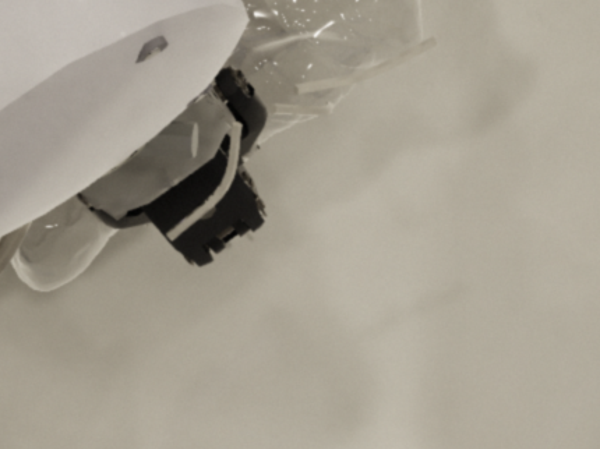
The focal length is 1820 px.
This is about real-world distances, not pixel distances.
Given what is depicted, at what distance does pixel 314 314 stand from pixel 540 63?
11.7cm

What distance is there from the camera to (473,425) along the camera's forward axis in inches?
22.83

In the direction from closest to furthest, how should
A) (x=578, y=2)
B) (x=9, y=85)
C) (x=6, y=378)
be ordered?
(x=9, y=85) < (x=6, y=378) < (x=578, y=2)

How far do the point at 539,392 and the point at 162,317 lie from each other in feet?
0.41

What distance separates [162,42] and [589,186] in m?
0.37

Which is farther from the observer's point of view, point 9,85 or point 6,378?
point 6,378

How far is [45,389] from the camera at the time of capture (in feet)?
1.86

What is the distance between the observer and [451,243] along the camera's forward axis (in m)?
0.59

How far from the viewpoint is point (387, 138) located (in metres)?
0.60

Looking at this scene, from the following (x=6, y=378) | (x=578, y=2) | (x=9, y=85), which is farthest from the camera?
(x=578, y=2)

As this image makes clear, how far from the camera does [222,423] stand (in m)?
0.57

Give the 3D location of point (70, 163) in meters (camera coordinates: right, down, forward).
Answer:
(-0.035, -0.009, 0.277)

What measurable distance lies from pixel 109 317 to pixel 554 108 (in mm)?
165

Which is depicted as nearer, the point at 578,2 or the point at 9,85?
the point at 9,85

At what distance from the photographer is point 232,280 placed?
58.2 cm

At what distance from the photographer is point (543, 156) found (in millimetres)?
606

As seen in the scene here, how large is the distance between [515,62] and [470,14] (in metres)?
0.02

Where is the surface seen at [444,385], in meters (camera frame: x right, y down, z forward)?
(0.046, 0.052, 0.582)

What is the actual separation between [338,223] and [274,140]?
3.5 cm

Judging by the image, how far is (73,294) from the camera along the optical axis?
0.57 metres

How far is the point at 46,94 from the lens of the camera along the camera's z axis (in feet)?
0.81

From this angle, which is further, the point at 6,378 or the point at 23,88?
the point at 6,378

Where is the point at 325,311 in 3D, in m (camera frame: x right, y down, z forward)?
(0.008, 0.028, 0.583)
